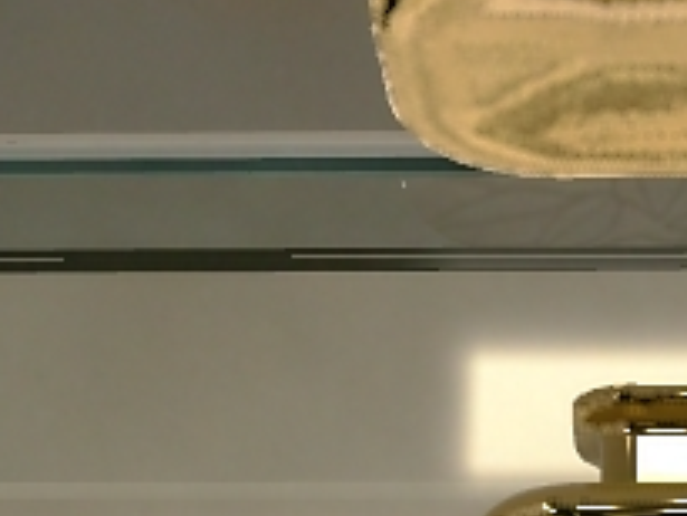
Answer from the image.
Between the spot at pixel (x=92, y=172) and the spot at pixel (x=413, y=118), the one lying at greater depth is the spot at pixel (x=92, y=172).
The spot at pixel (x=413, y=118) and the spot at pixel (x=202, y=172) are 2 inches apart.
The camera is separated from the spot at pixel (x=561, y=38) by 5 inches.
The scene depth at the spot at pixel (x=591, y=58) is 5 inches.
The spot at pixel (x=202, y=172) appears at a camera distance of 7 inches.
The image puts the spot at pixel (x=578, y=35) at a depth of 5 inches.
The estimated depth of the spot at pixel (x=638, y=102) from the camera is 5 inches.
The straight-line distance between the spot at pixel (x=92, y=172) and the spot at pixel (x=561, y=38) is 2 inches.
